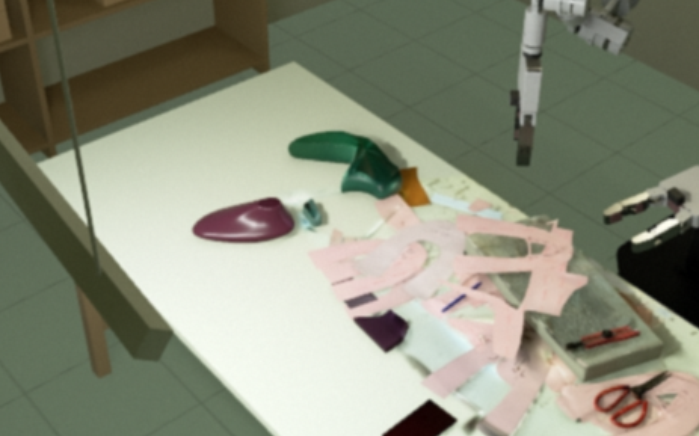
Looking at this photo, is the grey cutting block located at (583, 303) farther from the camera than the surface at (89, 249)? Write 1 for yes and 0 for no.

1

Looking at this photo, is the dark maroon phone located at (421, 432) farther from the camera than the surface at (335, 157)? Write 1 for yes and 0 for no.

0

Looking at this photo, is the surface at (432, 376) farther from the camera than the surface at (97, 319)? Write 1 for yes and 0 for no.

0

